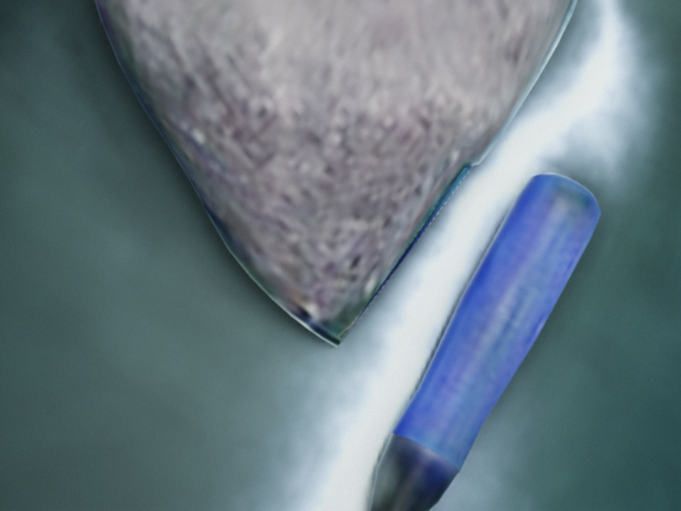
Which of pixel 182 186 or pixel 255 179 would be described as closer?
pixel 255 179

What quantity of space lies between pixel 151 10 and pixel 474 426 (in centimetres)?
11.4

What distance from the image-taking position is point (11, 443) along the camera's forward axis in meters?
0.371

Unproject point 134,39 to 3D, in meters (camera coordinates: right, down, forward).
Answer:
(-0.045, -0.047, 0.362)

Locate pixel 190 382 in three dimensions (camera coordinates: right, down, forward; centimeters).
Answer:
(-3.4, 2.9, 37.8)

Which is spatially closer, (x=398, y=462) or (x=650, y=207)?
(x=398, y=462)

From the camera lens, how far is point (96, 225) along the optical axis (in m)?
0.382

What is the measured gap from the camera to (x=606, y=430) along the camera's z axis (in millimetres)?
387

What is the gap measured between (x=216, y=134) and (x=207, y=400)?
0.202 ft

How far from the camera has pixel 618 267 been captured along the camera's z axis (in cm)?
39.5

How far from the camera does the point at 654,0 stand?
16.05 inches

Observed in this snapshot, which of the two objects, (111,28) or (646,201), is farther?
(646,201)

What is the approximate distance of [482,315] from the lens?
37.0 cm

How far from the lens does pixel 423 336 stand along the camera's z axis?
386mm

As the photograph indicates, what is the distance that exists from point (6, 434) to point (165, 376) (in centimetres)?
3.7

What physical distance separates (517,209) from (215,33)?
0.263 feet

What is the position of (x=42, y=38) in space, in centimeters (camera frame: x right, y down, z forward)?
(-6.9, -5.0, 38.9)

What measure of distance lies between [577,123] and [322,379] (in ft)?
0.285

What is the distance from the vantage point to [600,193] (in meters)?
0.397

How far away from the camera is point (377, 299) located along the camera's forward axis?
1.269 feet
